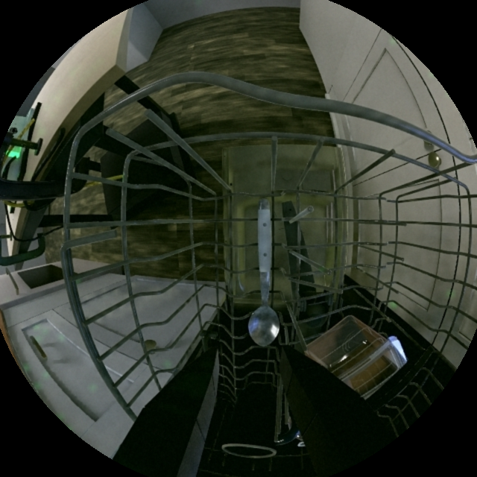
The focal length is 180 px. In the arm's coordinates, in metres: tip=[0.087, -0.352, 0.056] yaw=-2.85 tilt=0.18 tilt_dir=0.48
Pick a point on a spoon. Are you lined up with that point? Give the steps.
Spoon: pixel (265, 335)
Spot straight below the gripper: (263, 278)
Gap right in the image ≈ 0.008 m
Gap up in the image ≈ -0.083 m
Image right, in the arm's axes = (cos(yaw), sin(yaw)) = (cos(-2.85), sin(-2.85)) = (-0.958, -0.287)
Image up, in the arm's axes = (-sin(yaw), cos(yaw)) = (0.287, -0.958)
Move = gap right × image right + gap up × image up = 0.008 × (-0.958, -0.287) + (-0.083) × (0.287, -0.958) = (-0.031, 0.077) m
Target = tip + move = (0.087, -0.352) + (-0.031, 0.077) = (0.056, -0.275) m
Distance to move = √((-0.031)² + 0.077²) = 0.083 m
Lined up (within 0.02 m)? 0.083 ≥ 0.02, so no
